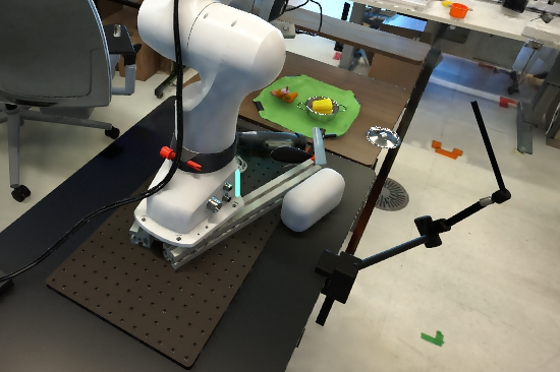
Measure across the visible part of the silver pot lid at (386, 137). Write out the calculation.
Actual size ≈ 9.8 cm
Endpoints: (366, 137), (400, 137)
Size in pixels = 400 - 366 = 34 px
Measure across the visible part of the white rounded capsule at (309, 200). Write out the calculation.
Actual size ≈ 15.8 cm
Endpoints: (283, 221), (342, 176)
Size in pixels = √((342 - 283)² + (221 - 176)²) = 74 px
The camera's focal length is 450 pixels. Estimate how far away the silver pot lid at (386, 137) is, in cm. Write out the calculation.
Distance = focal length · actual size / size in pixels = 450 · 9.8 / 34 = 129.7 cm
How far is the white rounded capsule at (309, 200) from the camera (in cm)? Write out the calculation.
Distance = focal length · actual size / size in pixels = 450 · 15.8 / 74 = 96.1 cm
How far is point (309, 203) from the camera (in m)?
0.885
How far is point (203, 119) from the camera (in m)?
0.741
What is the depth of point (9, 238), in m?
0.882
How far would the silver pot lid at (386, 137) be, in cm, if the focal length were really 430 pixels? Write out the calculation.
Distance = focal length · actual size / size in pixels = 430 · 9.8 / 34 = 123.9 cm
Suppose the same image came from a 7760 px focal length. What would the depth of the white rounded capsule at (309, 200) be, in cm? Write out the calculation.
Distance = focal length · actual size / size in pixels = 7760 · 15.8 / 74 = 1656.9 cm
